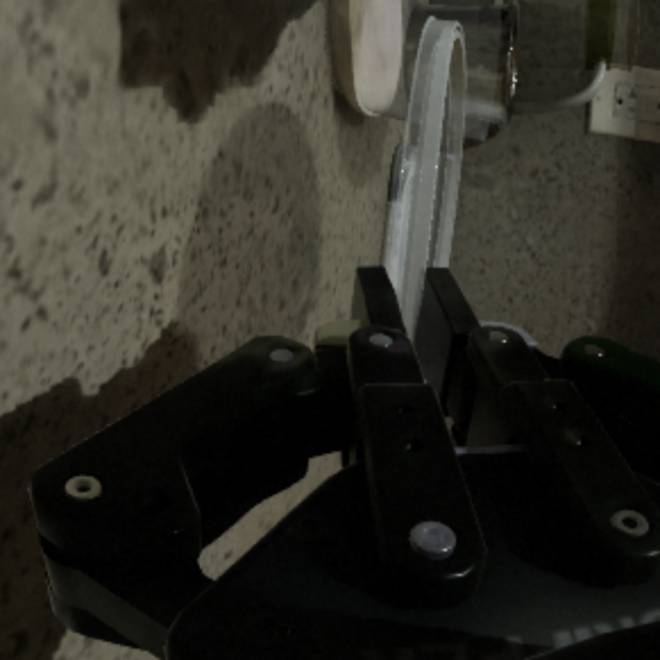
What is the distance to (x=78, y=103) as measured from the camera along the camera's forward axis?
149 millimetres

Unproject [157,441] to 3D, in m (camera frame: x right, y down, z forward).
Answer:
(-0.024, 0.016, 0.094)

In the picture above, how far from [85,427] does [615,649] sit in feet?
0.55

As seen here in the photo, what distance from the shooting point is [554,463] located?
8.9cm

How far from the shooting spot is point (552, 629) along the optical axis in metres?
0.07

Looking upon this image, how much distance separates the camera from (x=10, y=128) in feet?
0.42

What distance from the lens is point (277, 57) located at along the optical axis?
255 mm

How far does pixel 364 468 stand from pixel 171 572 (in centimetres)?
3.1

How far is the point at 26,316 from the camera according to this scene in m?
0.15

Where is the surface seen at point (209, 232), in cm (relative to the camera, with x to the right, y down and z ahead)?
(-4.2, -3.4, 23.1)

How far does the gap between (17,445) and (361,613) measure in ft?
0.38

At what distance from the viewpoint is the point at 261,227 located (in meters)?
0.27

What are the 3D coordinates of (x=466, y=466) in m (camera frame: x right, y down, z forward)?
(0.020, 0.020, 0.097)

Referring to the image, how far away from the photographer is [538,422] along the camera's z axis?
0.316ft

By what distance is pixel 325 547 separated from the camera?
3.21 inches
